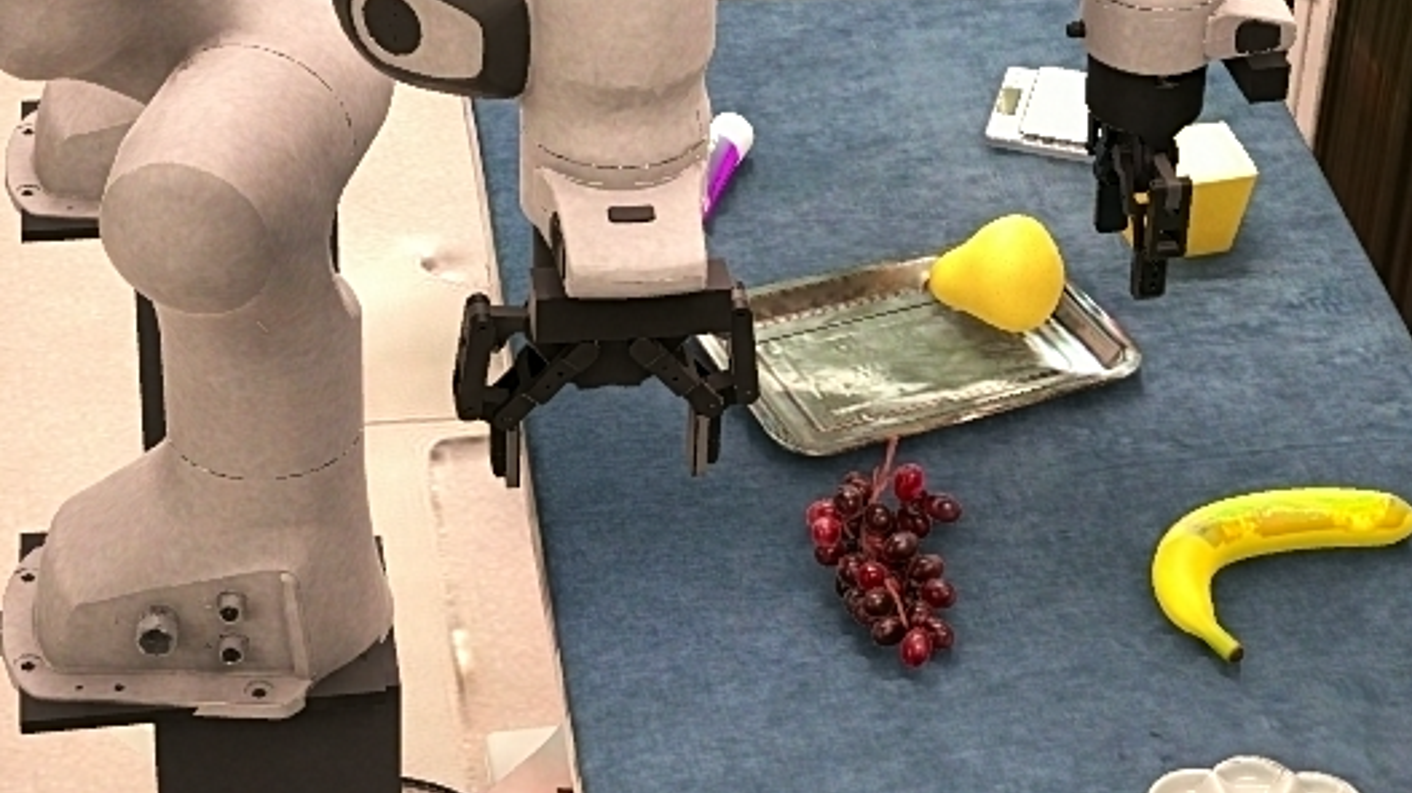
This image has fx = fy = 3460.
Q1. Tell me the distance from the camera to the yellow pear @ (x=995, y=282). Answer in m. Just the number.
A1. 2.32

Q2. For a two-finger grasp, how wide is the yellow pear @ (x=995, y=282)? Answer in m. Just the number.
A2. 0.08

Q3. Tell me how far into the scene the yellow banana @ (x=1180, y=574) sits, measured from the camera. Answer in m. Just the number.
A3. 2.11

